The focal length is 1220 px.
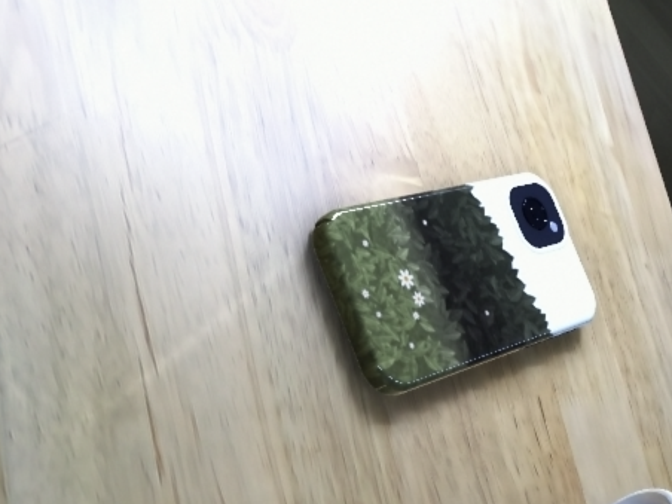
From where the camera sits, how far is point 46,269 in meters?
0.392

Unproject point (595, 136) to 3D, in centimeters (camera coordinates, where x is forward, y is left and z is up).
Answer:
(62.1, -13.4, 6.0)

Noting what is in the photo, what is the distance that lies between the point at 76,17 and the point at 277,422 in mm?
159

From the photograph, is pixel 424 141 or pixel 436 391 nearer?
pixel 436 391

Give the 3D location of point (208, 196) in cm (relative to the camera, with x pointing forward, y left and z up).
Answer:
(44.5, 4.6, 2.0)

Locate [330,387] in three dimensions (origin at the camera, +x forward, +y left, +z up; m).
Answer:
(0.448, 0.002, -0.050)

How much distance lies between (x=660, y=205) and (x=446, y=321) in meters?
0.208

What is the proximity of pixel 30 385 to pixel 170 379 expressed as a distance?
0.160ft

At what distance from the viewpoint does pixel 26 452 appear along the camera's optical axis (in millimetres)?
366

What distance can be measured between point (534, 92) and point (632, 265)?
99 mm

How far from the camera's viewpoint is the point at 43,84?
0.418 metres

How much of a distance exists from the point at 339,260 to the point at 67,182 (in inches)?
4.16

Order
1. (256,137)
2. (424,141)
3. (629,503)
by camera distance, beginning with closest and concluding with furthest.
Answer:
(629,503) → (256,137) → (424,141)

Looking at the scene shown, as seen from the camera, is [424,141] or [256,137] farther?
[424,141]

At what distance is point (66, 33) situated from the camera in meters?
0.431

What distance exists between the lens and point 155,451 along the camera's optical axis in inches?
15.46

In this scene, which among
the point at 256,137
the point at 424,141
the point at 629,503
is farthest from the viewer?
the point at 424,141

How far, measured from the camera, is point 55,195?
40.4cm

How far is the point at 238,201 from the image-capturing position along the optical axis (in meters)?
0.453

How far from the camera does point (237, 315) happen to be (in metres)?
0.433

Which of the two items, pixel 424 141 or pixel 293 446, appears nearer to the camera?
pixel 293 446

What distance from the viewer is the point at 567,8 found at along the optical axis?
25.56 inches
